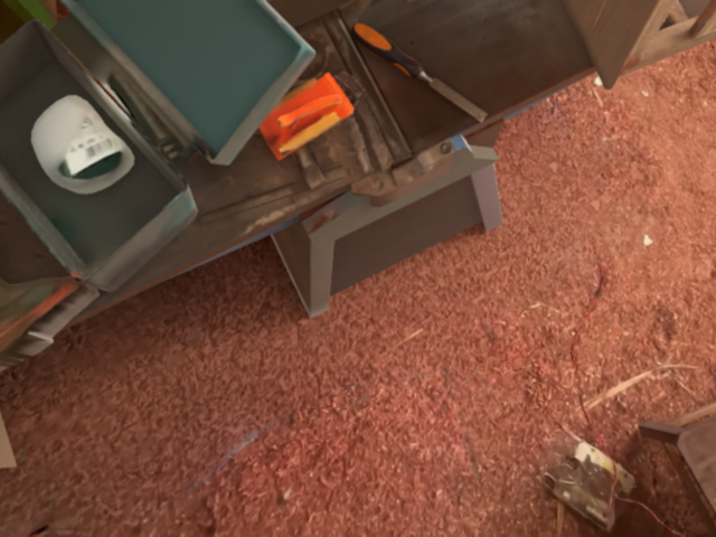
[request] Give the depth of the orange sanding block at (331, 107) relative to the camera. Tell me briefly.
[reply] From the lens, the orange sanding block at (331, 107) is about 1.053 m away.
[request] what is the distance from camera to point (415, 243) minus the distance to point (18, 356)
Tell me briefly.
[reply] Along the optical axis, point (415, 243) is offset behind point (18, 356) by 0.644 m.
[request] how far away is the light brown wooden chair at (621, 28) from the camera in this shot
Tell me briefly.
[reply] The range from the camera to the light brown wooden chair at (621, 28) is 0.958 m.
